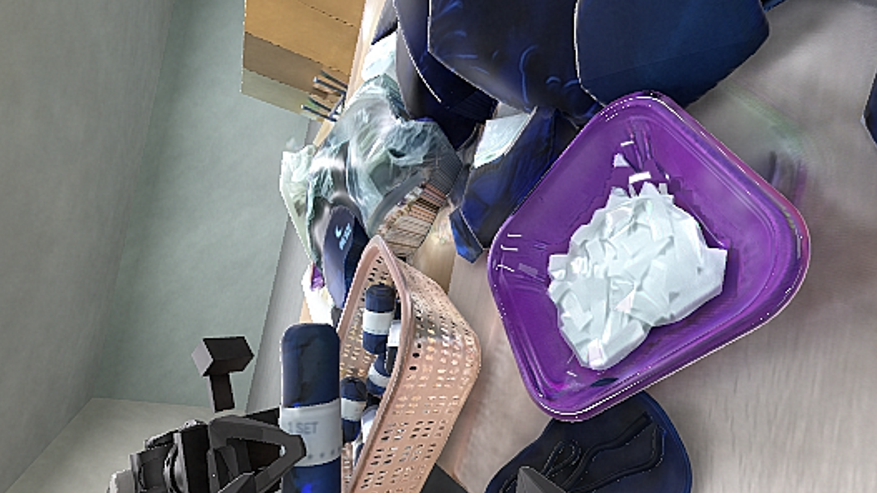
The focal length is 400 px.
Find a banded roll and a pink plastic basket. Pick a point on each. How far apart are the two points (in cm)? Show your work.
Banded roll: at (302, 377), depth ≈ 27.7 cm
Pink plastic basket: at (440, 365), depth ≈ 38.9 cm
Difference across the image ≈ 11.2 cm
Depth difference = 38.9 - 27.7 = 11.2 cm
Total distance = sqrt(difference across the image^2 + depth difference^2) = sqrt(11.2^2 + 11.2^2) = 15.8 cm
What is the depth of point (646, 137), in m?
0.280
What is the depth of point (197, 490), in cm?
30.0
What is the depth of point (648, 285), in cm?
27.3
